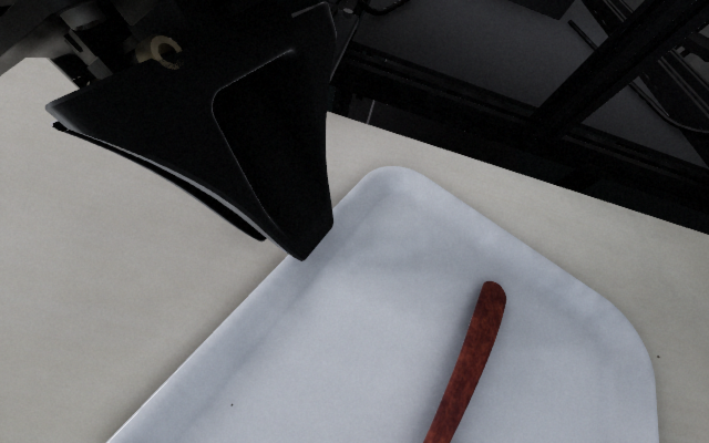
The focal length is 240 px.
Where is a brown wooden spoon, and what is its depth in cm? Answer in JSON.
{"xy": [490, 305], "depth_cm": 13.4}
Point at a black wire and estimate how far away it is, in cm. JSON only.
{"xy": [376, 11], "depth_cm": 29.9}
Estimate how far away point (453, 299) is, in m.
0.14
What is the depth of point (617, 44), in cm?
20.4
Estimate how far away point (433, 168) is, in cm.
19.5
